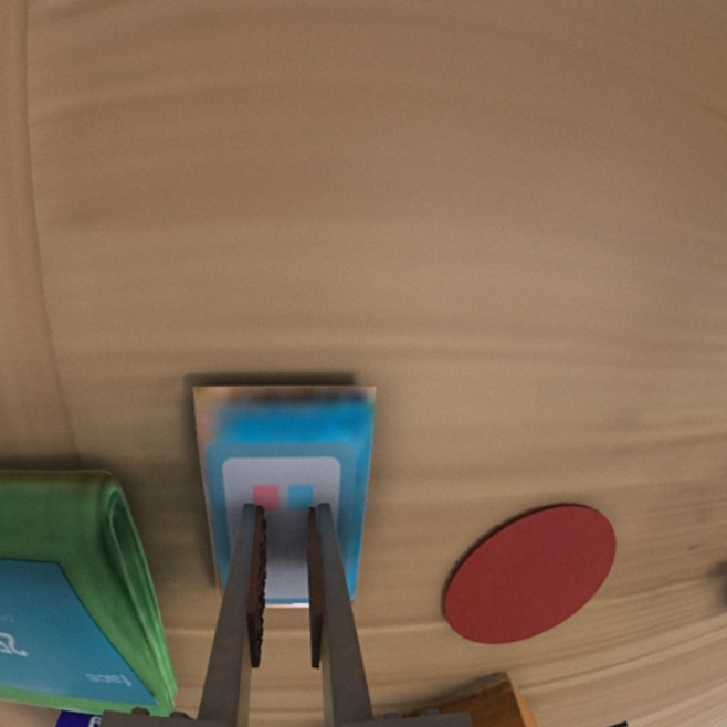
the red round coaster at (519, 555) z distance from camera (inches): 7.6
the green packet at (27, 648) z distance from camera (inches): 5.4
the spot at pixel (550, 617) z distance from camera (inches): 8.4
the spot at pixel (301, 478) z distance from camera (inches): 5.6
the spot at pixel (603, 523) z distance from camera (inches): 7.6
